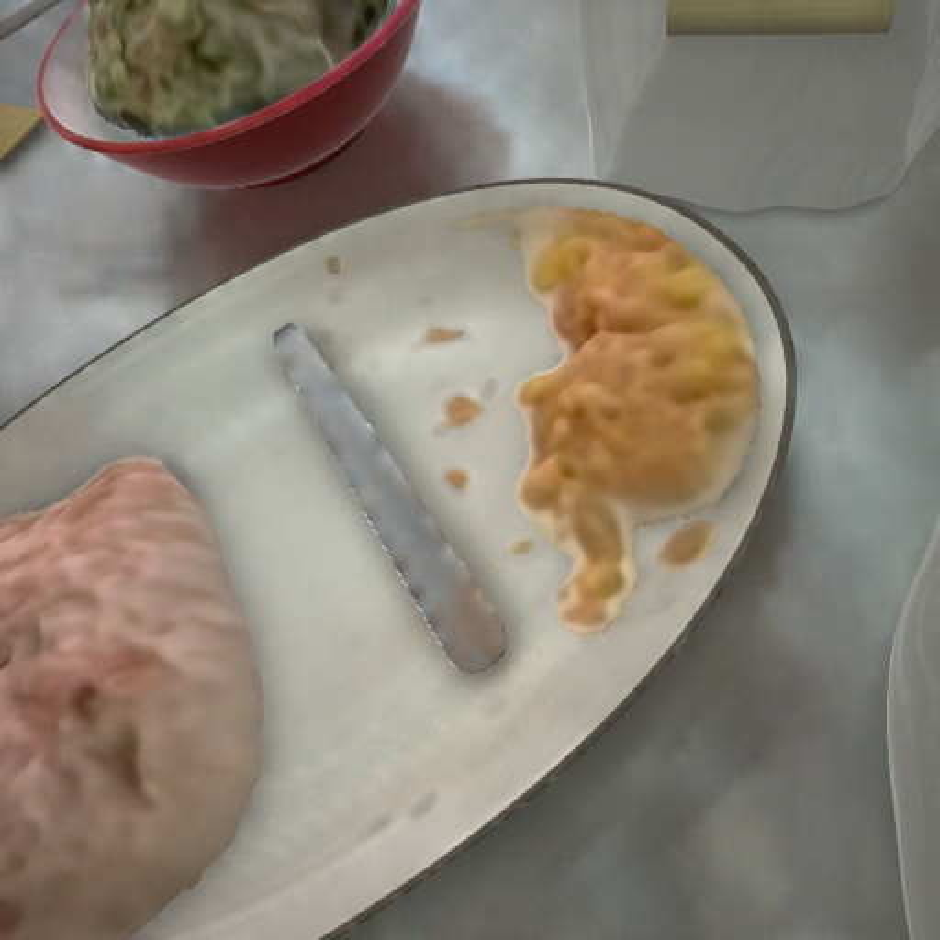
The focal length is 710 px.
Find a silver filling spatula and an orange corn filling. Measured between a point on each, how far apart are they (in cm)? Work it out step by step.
Silver filling spatula: at (384, 505), depth ≈ 20.7 cm
Orange corn filling: at (652, 349), depth ≈ 19.9 cm
Offset in the image plane ≈ 8.8 cm
Depth offset = 20.7 - 19.9 = 0.8 cm
Total distance = sqrt(offset in the image plane^2 + depth offset^2) = sqrt(8.8^2 + 0.8^2) = 8.8 cm
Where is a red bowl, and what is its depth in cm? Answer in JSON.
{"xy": [285, 133], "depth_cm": 26.0}
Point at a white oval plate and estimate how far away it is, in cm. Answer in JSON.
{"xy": [344, 808], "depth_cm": 17.2}
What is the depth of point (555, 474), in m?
0.20
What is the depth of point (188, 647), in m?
0.19
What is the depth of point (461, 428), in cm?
22.2
